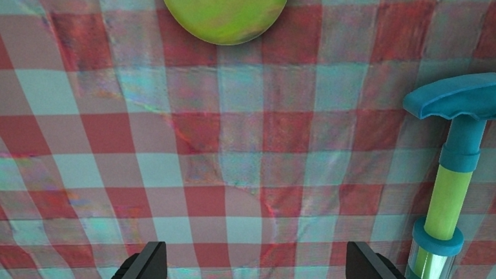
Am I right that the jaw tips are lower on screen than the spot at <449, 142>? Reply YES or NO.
YES.

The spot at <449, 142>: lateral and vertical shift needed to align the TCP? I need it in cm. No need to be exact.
Right: 12 centimetres and up: 5 centimetres.

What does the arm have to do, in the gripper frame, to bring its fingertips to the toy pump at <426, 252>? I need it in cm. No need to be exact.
Right: 13 centimetres, down: 4 centimetres and forward: 7 centimetres.

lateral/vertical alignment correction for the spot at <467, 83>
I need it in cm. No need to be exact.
Right: 12 centimetres and up: 8 centimetres.

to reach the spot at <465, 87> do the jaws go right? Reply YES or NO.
YES.

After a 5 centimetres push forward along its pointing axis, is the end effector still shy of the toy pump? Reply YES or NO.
YES.

